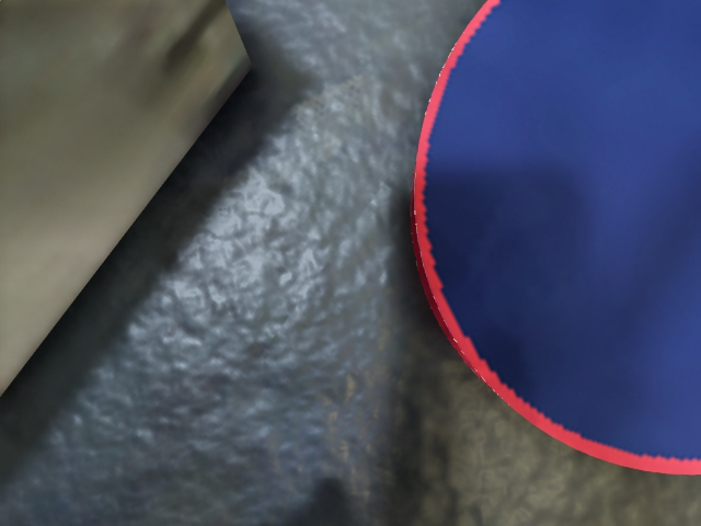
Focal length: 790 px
For this image, determine the depth of the spot at pixel [661, 287]. In mm, please. Answer: 135
So how far is the spot at pixel [475, 218] from the spot at pixel [658, 416]? In mm, please. Answer: 47
From where this photo was taken, how far away is the spot at pixel [658, 416]? In mm, please. Answer: 135
How far from the camera would you say the spot at pixel [640, 91] is? In mm, please. Answer: 134
what is distance of the spot at pixel [475, 218] to the camera
In mm, please. Answer: 133
Estimate depth: the spot at pixel [674, 145]. In mm, please. Answer: 134
Distance between the spot at pixel [484, 224] and the spot at pixel [661, 287] please
In mm, please. Answer: 32
Estimate the camera's range to the spot at pixel [642, 354]. In mm, please. Answer: 135
